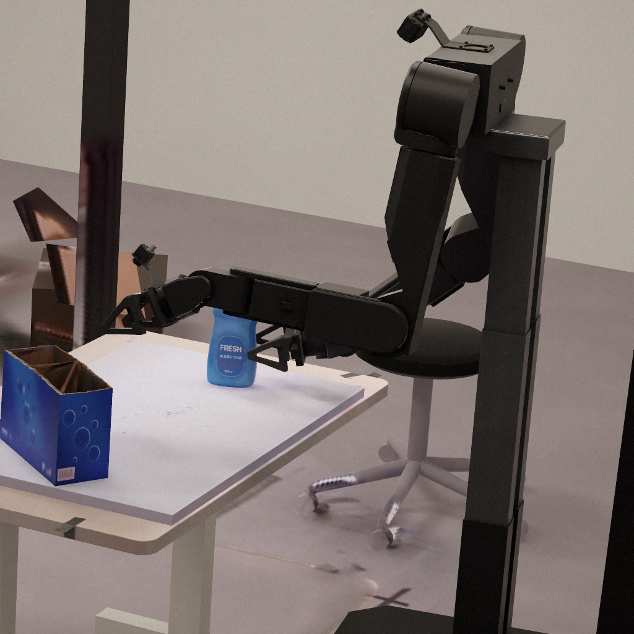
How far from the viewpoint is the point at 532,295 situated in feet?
12.998

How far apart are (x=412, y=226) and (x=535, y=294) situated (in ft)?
1.239

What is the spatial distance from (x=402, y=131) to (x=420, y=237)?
0.170 metres

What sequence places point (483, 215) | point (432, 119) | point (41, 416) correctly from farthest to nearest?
point (483, 215) → point (41, 416) → point (432, 119)

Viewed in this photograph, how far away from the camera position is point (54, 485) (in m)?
3.906

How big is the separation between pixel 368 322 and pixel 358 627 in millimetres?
907

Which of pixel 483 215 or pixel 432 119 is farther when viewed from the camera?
pixel 483 215

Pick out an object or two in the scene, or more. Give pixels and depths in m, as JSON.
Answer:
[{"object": "open blue cardboard box", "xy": [39, 417], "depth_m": 3.945}]

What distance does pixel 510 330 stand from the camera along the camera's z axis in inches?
155.58

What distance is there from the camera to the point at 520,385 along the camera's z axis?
13.024ft

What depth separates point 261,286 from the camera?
150.57 inches

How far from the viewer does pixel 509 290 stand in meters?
3.934

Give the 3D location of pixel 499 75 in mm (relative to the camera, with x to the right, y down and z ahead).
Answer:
(300, -396, 3862)

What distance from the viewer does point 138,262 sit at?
3.901m

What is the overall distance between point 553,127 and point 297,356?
2.493ft

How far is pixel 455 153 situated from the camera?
374.2 cm

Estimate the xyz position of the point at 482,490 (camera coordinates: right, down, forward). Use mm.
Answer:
(285, 298, 4039)

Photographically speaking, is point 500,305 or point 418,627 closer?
point 500,305
